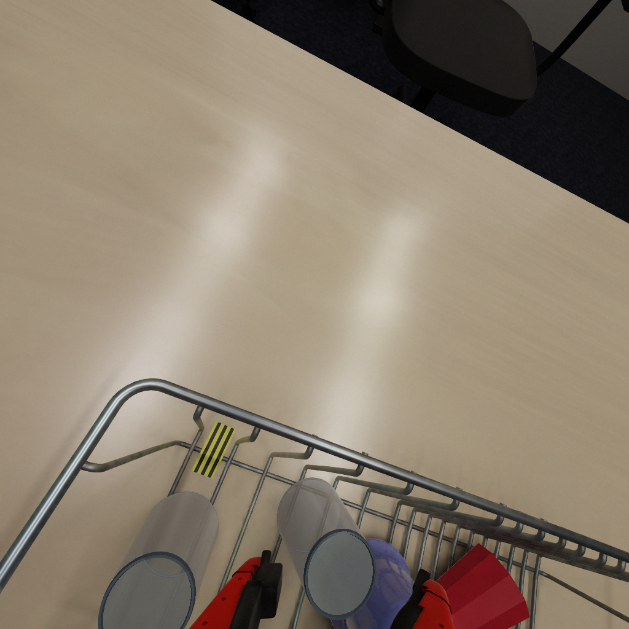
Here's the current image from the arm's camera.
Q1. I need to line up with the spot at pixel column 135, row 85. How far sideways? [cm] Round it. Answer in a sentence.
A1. Laterally, the spot at pixel column 135, row 85 lies away from the gripper tips by 16 centimeters to the left.

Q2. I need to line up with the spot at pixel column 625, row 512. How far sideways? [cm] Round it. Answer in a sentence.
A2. Laterally, the spot at pixel column 625, row 512 lies away from the gripper tips by 28 centimeters to the right.

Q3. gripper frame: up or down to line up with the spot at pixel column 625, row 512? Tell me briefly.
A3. It's down.

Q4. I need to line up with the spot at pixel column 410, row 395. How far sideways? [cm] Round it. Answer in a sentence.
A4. Laterally, the spot at pixel column 410, row 395 lies away from the gripper tips by 8 centimeters to the right.

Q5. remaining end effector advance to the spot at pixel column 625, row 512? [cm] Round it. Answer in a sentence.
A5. Measured along the approach axis, the fingertips are short of the spot at pixel column 625, row 512 by 14 centimeters.

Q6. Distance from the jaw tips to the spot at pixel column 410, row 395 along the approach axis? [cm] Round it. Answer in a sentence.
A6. For the fingertips to be even with the spot at pixel column 410, row 395, the arm must advance 11 centimeters.

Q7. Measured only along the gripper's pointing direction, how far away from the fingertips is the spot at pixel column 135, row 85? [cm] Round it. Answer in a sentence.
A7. Measured along the approach axis, the fingertips are short of the spot at pixel column 135, row 85 by 12 centimeters.

